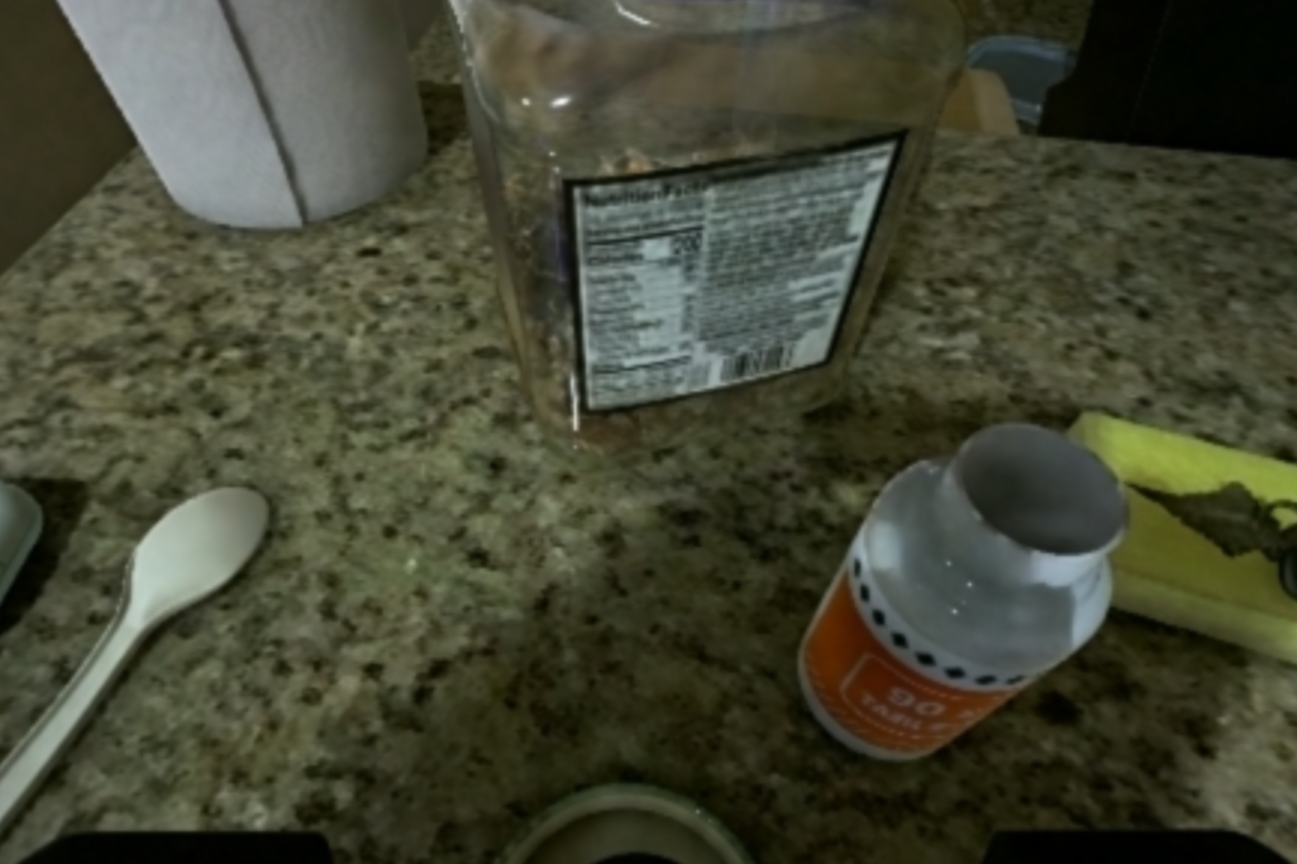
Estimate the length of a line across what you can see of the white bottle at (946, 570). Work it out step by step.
Physical size ~ 4.9 cm
Edges: (887, 487), (1028, 684)
Apparent size = sqrt((1028 - 887)**2 + (684 - 487)**2) = 242 px
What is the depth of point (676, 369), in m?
0.225
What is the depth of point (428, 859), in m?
0.185
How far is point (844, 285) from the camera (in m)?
0.218
